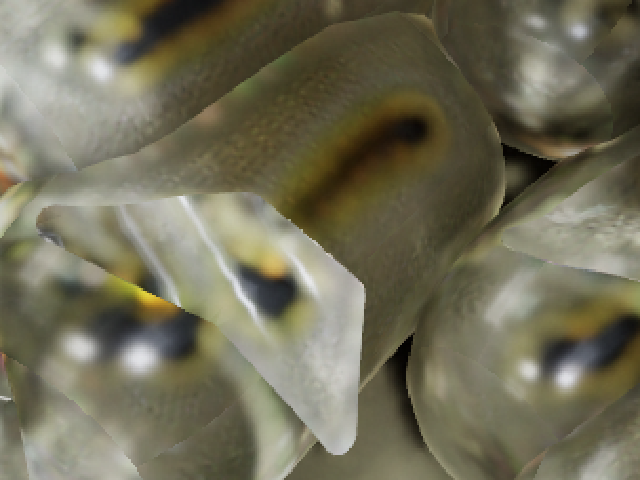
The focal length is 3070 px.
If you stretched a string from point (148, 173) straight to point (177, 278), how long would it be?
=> 1.1 inches.
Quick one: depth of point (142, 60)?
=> 25.9 inches.
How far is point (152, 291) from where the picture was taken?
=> 25.3 inches.
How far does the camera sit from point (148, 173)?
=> 25.9 inches.
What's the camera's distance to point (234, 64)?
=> 26.3 inches.
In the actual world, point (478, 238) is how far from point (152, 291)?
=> 3.2 inches.
